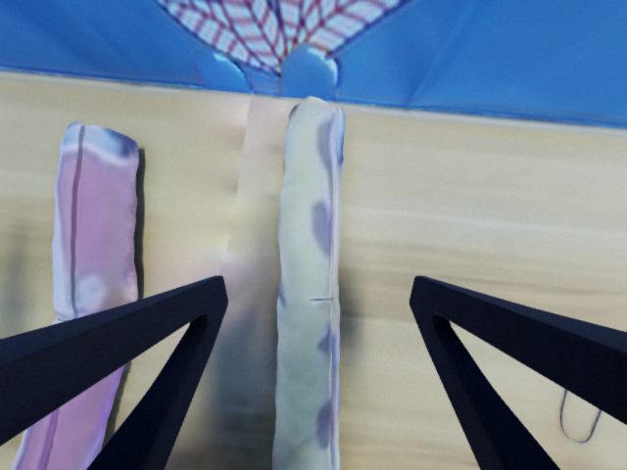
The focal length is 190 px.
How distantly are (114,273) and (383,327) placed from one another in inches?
8.11

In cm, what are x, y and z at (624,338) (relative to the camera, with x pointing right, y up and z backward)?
(4.8, -1.6, -2.9)

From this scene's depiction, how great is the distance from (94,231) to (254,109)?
5.99 inches

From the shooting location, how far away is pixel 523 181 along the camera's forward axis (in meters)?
0.16

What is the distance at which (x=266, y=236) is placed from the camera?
0.16m

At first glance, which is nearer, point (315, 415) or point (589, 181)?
point (315, 415)

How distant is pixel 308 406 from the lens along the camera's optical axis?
117 millimetres

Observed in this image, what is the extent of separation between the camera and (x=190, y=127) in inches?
6.57

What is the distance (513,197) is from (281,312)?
0.22 meters

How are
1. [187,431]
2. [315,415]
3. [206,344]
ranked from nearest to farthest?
[206,344], [315,415], [187,431]

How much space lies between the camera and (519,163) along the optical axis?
0.17m

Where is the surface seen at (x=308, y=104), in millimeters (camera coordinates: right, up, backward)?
(-4, 88, -126)

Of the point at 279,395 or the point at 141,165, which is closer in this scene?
the point at 279,395

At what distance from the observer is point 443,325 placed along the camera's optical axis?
0.206 feet

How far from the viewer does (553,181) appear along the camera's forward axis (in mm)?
164

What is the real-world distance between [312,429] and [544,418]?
189 mm

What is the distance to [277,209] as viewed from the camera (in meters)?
0.16
